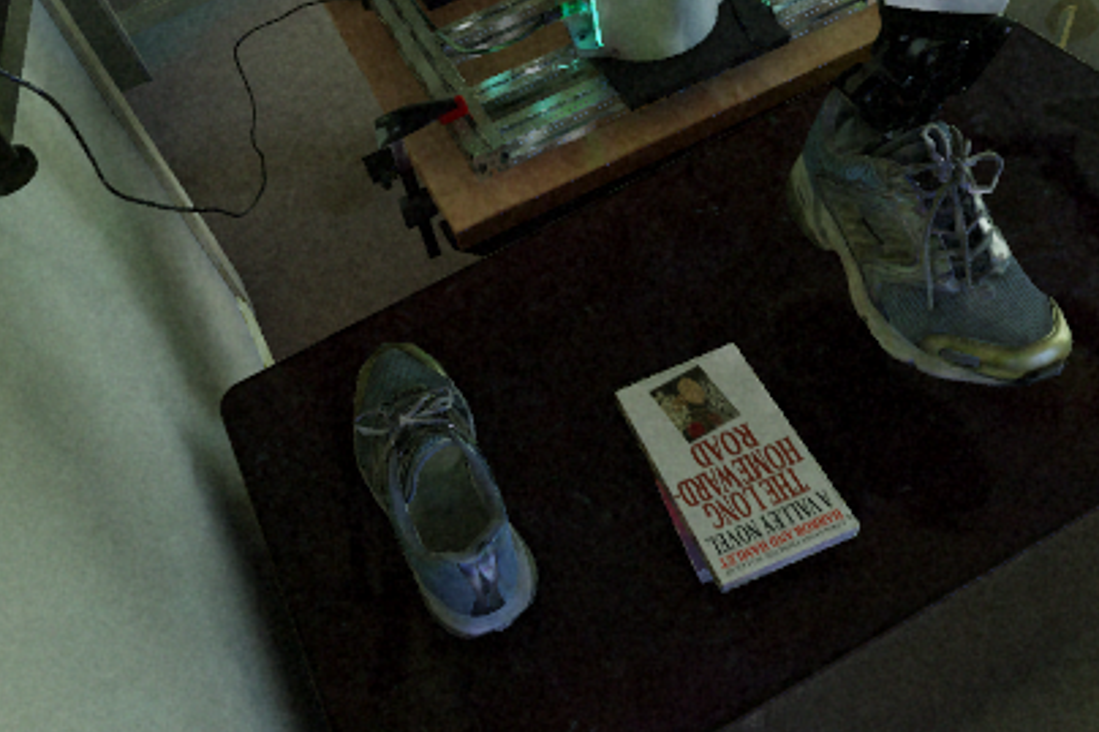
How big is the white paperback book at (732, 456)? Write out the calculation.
True span ≈ 17.8 cm
Endpoints: (682, 364), (792, 563)
Span in the image = √((792 - 682)² + (563 - 364)²) = 227 px
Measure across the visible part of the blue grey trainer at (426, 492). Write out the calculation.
True span ≈ 8.8 cm
Endpoints: (383, 511), (489, 466)
Span in the image = √((489 - 383)² + (511 - 466)²) = 115 px
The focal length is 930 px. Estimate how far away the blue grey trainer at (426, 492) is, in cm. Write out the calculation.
Distance from the camera = focal length · true span / span in the image = 930 · 8.8 / 115 = 71.2 cm
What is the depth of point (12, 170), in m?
0.557
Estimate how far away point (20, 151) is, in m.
0.565
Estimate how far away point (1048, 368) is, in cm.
59.6
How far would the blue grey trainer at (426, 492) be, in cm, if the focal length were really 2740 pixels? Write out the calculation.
Distance from the camera = focal length · true span / span in the image = 2740 · 8.8 / 115 = 209.7 cm
